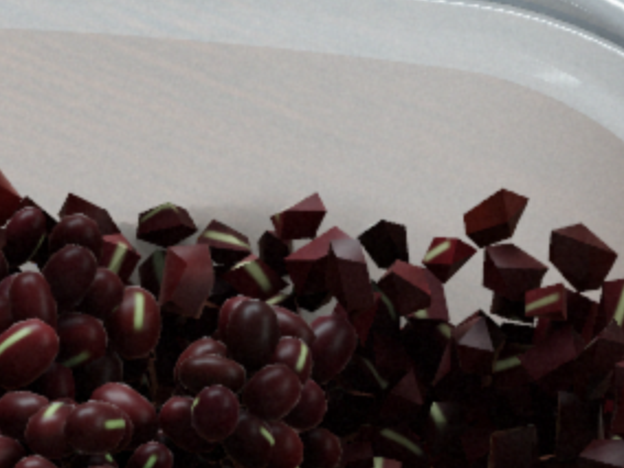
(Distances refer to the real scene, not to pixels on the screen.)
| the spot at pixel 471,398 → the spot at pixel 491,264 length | 1.7 cm |
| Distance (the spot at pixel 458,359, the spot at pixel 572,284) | 1.8 cm |
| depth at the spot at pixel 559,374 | 69.3 cm |
